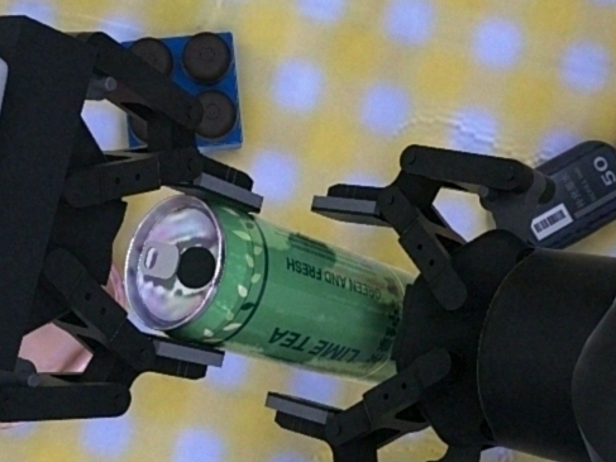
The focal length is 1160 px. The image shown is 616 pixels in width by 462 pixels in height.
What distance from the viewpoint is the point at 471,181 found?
453mm

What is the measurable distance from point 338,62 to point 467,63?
0.249 ft

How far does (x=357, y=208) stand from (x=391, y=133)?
0.20 metres

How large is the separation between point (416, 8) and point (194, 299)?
316 mm

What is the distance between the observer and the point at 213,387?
665mm

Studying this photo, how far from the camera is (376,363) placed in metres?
0.51

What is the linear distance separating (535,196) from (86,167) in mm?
172

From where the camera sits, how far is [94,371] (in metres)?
0.42

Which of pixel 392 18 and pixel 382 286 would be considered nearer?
pixel 382 286

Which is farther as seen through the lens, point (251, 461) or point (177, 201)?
point (251, 461)

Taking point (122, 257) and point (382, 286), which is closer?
point (382, 286)

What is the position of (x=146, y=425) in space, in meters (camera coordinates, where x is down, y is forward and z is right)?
(0.111, 0.660, -0.092)

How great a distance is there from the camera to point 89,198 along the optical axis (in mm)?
388

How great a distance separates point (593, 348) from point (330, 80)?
0.45 metres

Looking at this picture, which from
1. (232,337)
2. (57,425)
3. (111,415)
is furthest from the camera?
(57,425)

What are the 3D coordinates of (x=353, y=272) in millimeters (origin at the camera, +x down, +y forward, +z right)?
(18, 492, 19)

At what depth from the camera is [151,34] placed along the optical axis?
26.75 inches

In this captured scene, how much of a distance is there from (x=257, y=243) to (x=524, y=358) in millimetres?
113

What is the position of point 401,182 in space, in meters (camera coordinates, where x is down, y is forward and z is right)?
(-0.020, 0.482, 0.038)

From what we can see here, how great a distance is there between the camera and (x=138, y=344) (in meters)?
0.42

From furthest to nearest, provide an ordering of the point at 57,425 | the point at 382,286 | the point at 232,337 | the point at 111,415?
the point at 57,425 > the point at 382,286 > the point at 232,337 > the point at 111,415

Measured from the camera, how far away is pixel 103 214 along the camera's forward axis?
40.4 centimetres

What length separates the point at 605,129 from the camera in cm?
69.4
